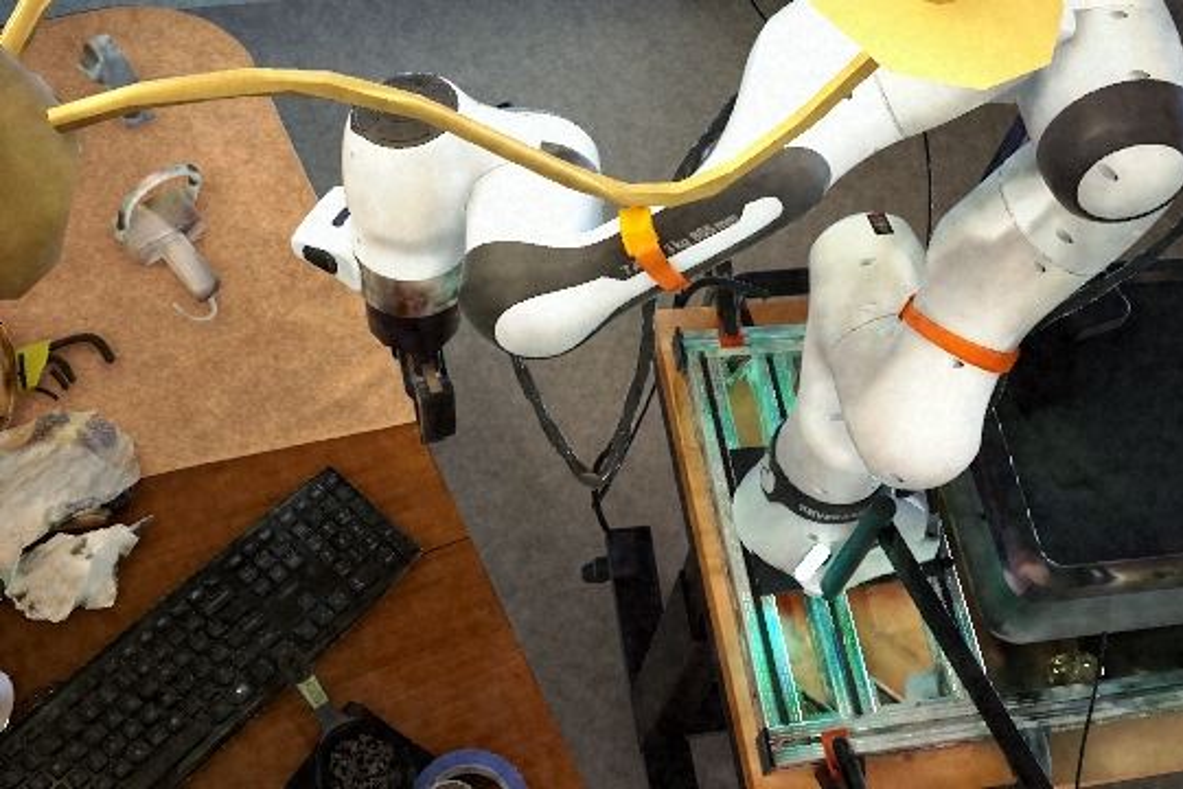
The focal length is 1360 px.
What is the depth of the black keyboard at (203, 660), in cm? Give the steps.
Physical size: about 14.1 cm
Edge pixels: (155, 603), (253, 718)
Size in pixels = sqrt((253 - 155)^2 + (718 - 603)^2) = 151 px
Distance from the camera = focal length * physical size / size in pixels = 1360 * 14.1 / 151 = 127.0 cm
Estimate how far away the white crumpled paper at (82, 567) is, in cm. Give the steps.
Physical size: about 7.2 cm
Edge pixels: (72, 534), (95, 608)
Size in pixels = sqrt((95 - 72)^2 + (608 - 534)^2) = 77 px
Distance from the camera = focal length * physical size / size in pixels = 1360 * 7.2 / 77 = 127.2 cm
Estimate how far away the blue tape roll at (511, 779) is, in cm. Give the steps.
Physical size: about 7.8 cm
Edge pixels: (425, 769), (514, 769)
Size in pixels = 514 - 425 = 89 px
Distance from the camera = focal length * physical size / size in pixels = 1360 * 7.8 / 89 = 119.2 cm
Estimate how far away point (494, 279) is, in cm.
87.5
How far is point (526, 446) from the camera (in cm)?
229.7
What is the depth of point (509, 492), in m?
2.248
